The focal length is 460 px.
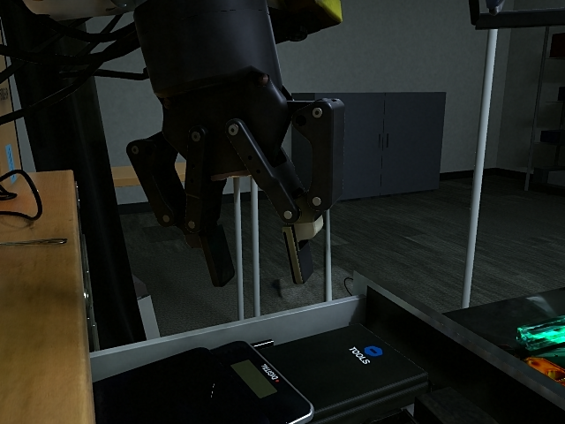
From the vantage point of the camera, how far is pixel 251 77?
25.1 centimetres

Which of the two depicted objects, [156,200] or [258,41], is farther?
[156,200]

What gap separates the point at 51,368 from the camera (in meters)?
0.282

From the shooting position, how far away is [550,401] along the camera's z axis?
0.374 meters

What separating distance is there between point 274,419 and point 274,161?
0.814 ft

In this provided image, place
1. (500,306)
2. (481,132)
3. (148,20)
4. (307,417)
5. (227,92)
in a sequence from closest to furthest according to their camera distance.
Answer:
(148,20), (227,92), (307,417), (500,306), (481,132)

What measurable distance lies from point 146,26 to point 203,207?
10.7 centimetres

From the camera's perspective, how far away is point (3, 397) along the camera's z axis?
0.256 m

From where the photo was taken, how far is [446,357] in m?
0.479

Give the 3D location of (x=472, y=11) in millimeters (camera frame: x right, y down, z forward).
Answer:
(325, -341, 783)

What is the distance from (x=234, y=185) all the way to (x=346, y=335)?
1.518m

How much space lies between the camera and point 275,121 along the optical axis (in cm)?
25.4

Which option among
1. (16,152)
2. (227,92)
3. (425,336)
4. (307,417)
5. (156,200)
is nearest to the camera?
(227,92)

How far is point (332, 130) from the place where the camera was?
0.241 meters

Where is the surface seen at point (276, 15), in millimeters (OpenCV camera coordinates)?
(-4, -130, 304)

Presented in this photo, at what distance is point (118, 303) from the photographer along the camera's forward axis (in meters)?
1.341

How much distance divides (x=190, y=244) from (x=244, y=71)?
0.393 ft

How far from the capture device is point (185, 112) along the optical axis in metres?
0.272

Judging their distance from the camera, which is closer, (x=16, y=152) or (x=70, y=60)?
(x=70, y=60)

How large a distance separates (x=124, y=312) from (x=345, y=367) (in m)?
1.049

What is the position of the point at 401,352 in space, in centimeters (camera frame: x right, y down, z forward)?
(14.2, 16.7, 54.9)

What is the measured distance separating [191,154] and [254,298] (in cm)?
171.3

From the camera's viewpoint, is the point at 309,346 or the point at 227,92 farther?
the point at 309,346
